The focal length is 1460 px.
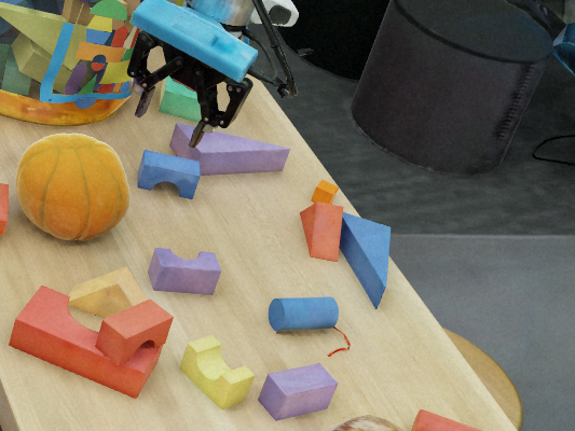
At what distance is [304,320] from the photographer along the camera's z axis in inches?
68.13

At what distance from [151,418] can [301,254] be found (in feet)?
1.40

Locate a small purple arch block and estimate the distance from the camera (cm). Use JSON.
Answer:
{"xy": [186, 279], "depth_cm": 173.3}

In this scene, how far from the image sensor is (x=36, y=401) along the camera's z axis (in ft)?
4.94

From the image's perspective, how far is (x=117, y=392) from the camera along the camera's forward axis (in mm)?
1555

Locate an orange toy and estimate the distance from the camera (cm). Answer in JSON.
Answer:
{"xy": [94, 181], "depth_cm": 171.5}

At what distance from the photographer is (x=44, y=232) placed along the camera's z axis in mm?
1763

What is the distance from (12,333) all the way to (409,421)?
46.0cm

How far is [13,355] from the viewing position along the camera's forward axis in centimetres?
155.5

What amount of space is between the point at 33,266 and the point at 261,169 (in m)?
0.45

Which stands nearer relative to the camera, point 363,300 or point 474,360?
point 363,300

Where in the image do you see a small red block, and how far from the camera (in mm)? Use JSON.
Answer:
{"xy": [119, 345], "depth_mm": 1523}

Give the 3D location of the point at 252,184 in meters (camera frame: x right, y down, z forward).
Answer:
(-0.047, -0.042, 2.009)

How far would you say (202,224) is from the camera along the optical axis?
188.5cm

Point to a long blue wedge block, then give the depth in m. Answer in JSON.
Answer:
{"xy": [372, 245], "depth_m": 1.897}

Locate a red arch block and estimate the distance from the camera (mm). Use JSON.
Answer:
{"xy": [46, 319], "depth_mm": 1561}

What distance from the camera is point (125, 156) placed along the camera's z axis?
1968 millimetres

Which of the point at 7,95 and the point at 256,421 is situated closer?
the point at 256,421

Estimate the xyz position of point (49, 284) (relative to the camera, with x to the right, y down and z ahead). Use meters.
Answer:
(-0.274, 0.080, 1.677)

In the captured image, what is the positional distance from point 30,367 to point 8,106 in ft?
1.71

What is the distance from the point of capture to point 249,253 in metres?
1.86

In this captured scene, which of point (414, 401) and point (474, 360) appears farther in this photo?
point (474, 360)
